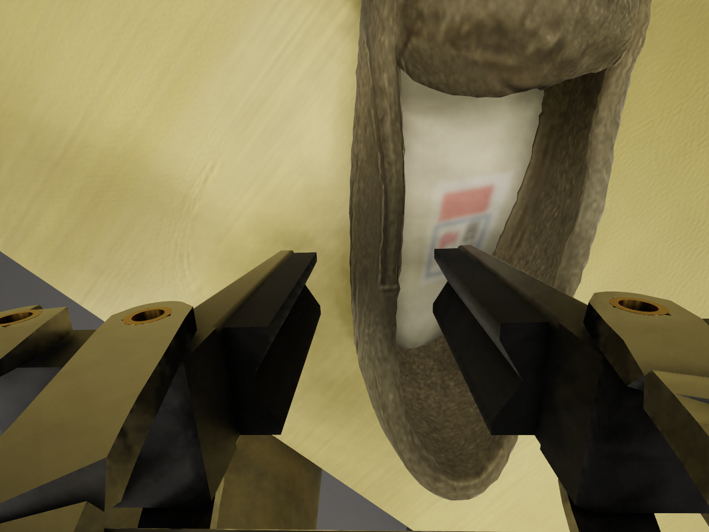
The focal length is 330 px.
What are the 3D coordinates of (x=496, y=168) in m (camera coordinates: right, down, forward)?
(0.055, -0.038, 0.127)

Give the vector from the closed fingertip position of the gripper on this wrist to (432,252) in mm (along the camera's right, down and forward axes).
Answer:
(26, -11, 32)

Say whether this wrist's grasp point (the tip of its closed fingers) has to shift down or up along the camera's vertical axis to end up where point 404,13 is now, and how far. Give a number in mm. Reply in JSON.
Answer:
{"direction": "up", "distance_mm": 68}

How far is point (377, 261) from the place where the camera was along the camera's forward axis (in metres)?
0.092

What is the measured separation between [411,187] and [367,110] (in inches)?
1.54

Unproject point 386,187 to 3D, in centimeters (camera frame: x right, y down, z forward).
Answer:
(0.9, -2.2, 9.0)

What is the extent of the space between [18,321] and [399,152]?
0.268ft

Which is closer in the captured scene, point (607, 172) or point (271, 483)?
point (607, 172)

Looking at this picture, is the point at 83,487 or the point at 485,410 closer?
the point at 83,487

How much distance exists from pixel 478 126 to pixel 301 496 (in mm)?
240

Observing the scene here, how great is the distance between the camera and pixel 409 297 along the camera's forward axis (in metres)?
0.149

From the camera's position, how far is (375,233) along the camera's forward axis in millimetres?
94

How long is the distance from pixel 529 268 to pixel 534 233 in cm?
1.3

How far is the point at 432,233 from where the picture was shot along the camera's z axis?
135 mm

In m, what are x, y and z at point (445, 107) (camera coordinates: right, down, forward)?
(0.034, -0.060, 0.124)

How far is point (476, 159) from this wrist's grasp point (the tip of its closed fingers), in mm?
64

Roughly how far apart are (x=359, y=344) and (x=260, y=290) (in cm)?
4.5

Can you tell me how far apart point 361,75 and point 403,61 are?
23 millimetres

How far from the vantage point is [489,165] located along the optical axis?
127 millimetres

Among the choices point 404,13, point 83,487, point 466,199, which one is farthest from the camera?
point 466,199

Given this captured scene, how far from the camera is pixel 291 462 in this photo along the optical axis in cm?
22.7

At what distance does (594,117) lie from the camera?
0.289ft

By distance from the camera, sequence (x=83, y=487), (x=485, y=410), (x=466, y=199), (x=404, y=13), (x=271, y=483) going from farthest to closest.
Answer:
(x=271, y=483) > (x=466, y=199) > (x=404, y=13) > (x=485, y=410) > (x=83, y=487)

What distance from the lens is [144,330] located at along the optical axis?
41 millimetres

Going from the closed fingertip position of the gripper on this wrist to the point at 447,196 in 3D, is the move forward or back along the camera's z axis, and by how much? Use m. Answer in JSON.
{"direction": "forward", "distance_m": 0.022}

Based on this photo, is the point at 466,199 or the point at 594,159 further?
the point at 466,199

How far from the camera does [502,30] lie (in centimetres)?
7.0
